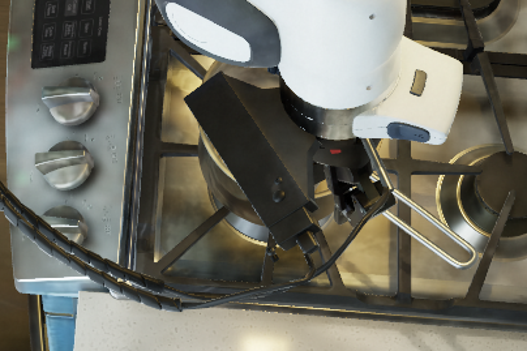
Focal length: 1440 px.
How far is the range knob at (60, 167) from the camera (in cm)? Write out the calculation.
Actual span ≈ 5.3 cm
Edge pixels: (43, 176), (91, 154)
Span in the image = sqrt((91 - 43)^2 + (176 - 154)^2) = 53 px
Depth = focal length * actual span / span in the image = 1440 * 5.3 / 53 = 144.0 cm
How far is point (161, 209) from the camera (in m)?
1.473
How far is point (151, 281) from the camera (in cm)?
104.1
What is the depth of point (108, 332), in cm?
139.2
